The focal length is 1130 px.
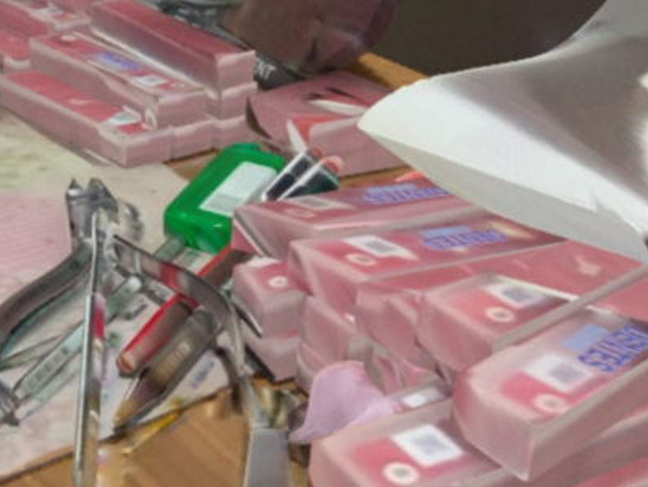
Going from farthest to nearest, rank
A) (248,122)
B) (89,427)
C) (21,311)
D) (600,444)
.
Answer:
(248,122) > (21,311) > (89,427) > (600,444)

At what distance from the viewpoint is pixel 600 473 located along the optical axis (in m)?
0.253

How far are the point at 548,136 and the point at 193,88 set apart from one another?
0.751 ft

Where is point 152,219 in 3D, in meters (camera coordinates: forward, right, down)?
(0.412, -0.062, -0.009)

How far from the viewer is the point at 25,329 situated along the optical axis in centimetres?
33.8

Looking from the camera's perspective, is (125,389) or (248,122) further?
(248,122)

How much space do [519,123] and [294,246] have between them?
7.7 centimetres

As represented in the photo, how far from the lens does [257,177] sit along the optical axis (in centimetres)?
42.8

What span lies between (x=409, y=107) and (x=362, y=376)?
67 mm

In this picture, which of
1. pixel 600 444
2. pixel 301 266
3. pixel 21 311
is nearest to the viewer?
pixel 600 444

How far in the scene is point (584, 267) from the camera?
0.938 ft

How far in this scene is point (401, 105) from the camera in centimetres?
27.1

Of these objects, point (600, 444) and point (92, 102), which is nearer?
point (600, 444)

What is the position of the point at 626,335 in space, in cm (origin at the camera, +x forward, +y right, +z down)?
(25.7, 6.9, 2.1)

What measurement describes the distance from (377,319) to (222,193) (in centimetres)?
13.3

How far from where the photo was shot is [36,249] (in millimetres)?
383

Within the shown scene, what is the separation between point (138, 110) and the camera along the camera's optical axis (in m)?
0.463

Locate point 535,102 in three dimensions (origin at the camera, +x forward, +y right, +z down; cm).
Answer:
(27.4, 5.1, -3.4)

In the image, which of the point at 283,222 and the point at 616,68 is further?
the point at 283,222

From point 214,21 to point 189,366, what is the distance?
263 millimetres

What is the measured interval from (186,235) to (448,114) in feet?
0.487

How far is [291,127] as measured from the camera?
0.449 m

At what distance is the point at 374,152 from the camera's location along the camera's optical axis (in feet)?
1.539
